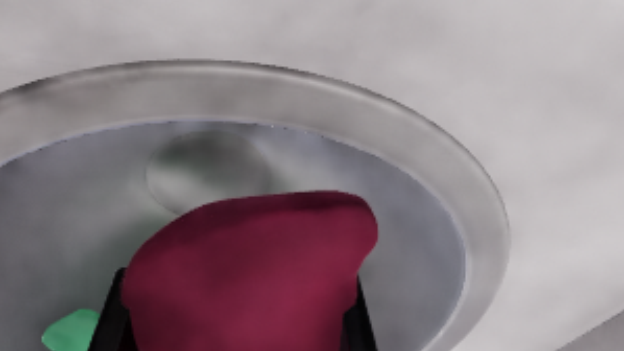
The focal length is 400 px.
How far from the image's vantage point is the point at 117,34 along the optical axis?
0.173 feet

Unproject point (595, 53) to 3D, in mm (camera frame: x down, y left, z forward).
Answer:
(-22, -46, 75)

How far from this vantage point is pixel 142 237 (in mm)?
162

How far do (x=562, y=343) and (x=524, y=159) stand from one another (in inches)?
3.92

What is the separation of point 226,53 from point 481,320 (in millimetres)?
118

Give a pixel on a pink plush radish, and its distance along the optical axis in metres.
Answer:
[253, 289], 0.089 metres

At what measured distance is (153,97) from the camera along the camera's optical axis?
60mm

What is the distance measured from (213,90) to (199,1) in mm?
14

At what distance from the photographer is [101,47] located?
2.10 inches

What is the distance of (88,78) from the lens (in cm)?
5.5

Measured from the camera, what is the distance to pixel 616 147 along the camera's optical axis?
3.68 inches

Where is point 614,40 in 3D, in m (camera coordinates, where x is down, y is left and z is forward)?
(-0.024, -0.049, 0.074)

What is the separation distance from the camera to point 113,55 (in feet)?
0.179

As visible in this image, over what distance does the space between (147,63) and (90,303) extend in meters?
0.132

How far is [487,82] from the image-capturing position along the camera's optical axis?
74mm
